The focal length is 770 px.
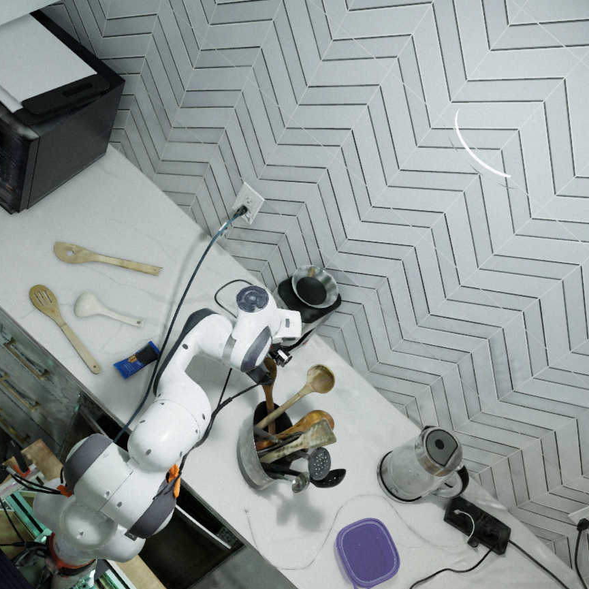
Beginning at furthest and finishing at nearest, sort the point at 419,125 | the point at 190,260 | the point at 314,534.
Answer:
the point at 190,260 > the point at 314,534 > the point at 419,125

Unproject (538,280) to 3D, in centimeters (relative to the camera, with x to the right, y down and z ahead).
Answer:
(56.5, -3.3, 177.8)

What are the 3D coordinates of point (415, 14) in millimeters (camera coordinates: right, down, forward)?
(247, -573, 1595)

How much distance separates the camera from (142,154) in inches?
94.28

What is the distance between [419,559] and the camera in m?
2.127

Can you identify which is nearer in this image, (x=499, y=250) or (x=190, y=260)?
(x=499, y=250)

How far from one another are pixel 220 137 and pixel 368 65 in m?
0.558

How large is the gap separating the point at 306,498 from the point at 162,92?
1192 millimetres

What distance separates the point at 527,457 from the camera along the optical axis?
7.007 feet

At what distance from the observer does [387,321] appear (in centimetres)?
216.3

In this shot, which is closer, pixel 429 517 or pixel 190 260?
pixel 429 517

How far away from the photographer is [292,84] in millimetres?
1889

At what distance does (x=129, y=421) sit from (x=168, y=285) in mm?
450

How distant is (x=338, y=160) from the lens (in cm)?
193.8

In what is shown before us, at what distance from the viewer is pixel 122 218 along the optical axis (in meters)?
2.335

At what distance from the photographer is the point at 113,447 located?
1404 mm

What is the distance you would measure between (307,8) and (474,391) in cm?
108.1
